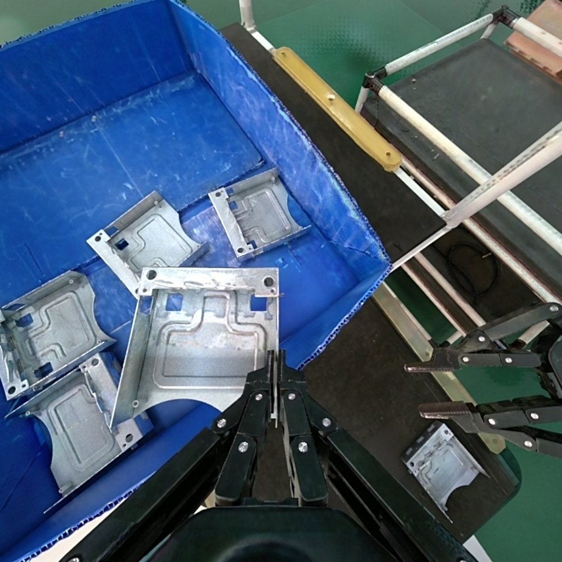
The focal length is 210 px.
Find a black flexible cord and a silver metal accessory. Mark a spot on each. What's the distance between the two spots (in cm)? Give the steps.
Black flexible cord: at (493, 257), depth ≈ 95.6 cm
Silver metal accessory: at (206, 341), depth ≈ 17.4 cm
Gap in the image plane ≈ 104.2 cm
Depth gap = 95.6 - 17.4 = 78.2 cm
Total distance = sqrt(gap in the image plane^2 + depth gap^2) = sqrt(104.2^2 + 78.2^2) = 130.3 cm
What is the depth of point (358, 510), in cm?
8.1
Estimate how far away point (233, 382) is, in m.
0.163
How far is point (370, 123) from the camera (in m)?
0.750
